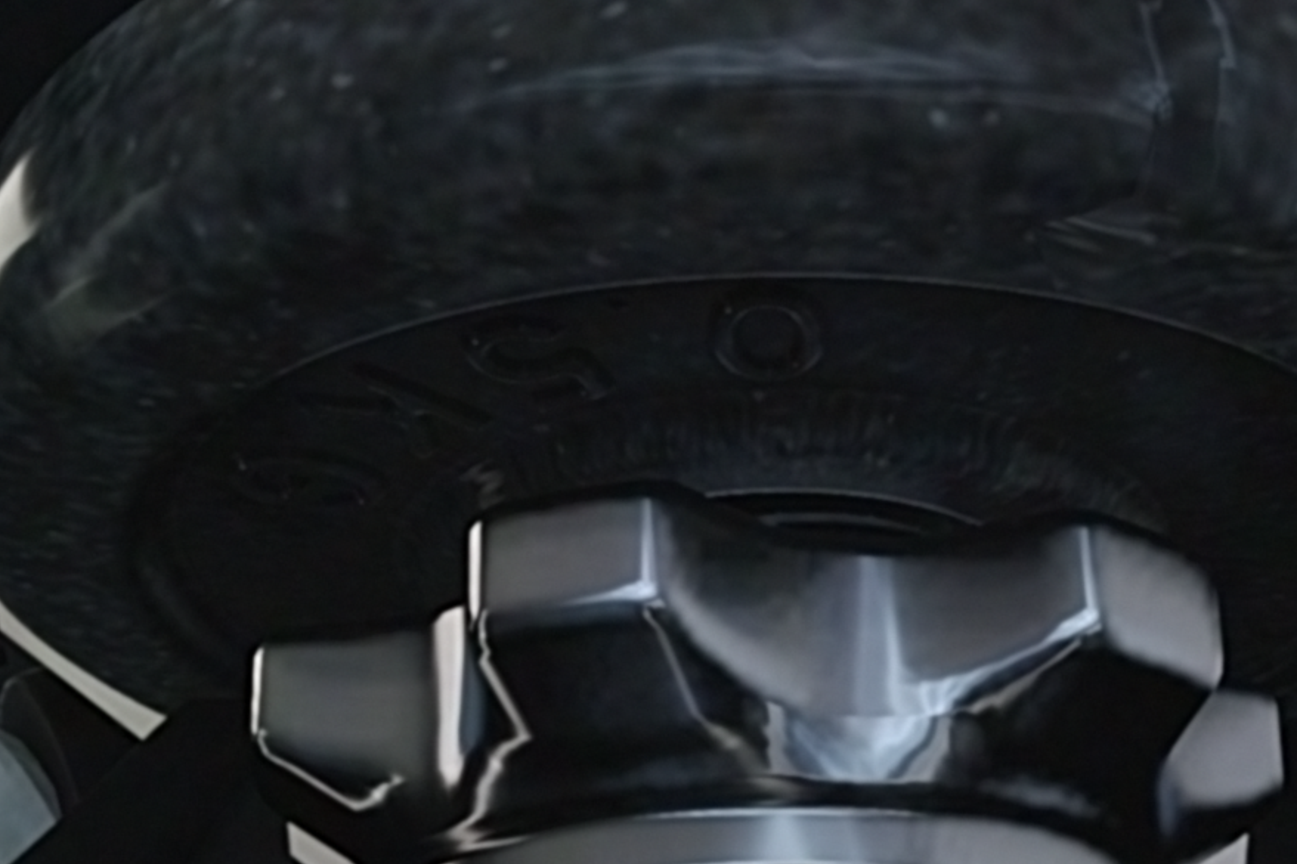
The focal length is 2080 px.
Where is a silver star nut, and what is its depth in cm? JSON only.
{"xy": [700, 641], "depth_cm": 9.0}
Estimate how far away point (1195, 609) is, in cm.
9.6
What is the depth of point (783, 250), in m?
0.085
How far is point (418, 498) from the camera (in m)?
0.110
